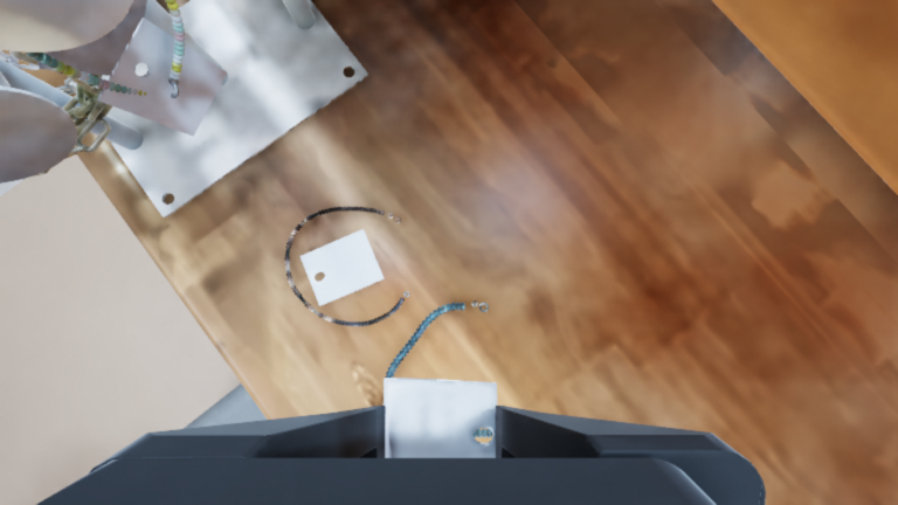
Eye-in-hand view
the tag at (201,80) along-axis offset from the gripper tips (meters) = 0.025
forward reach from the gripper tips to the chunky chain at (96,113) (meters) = 0.043
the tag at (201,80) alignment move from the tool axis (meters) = left 0.088, up 0.117
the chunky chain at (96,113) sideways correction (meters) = left 0.143
